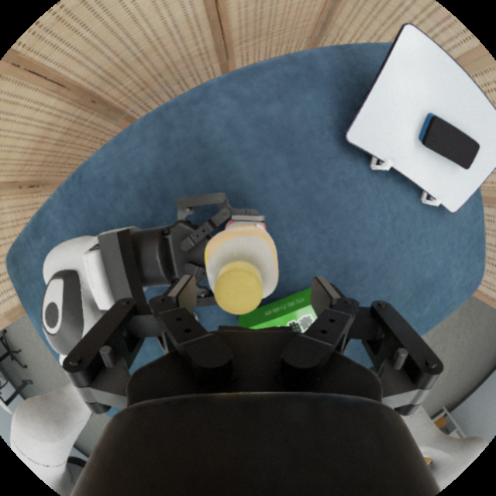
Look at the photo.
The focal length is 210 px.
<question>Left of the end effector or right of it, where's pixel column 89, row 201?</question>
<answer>left</answer>
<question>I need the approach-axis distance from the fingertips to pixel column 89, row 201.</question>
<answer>20.0 centimetres</answer>
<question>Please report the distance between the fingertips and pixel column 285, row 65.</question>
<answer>37.6 centimetres</answer>
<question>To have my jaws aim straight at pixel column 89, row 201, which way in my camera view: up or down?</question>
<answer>up</answer>
